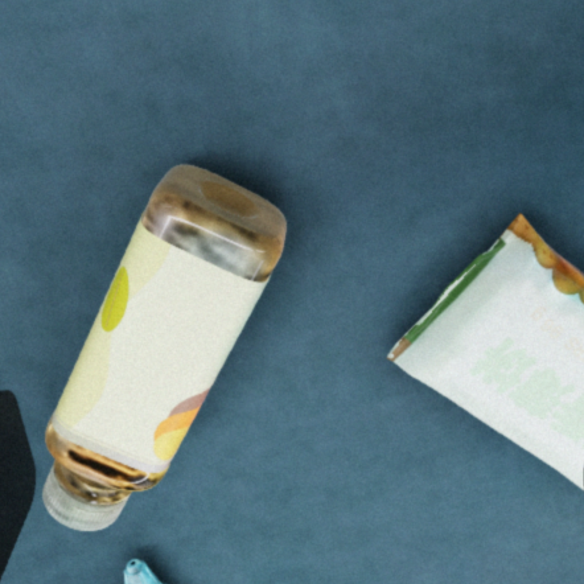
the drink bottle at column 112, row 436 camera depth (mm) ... 334
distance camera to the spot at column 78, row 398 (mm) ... 328
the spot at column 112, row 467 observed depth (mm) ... 341
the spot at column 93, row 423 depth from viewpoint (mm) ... 332
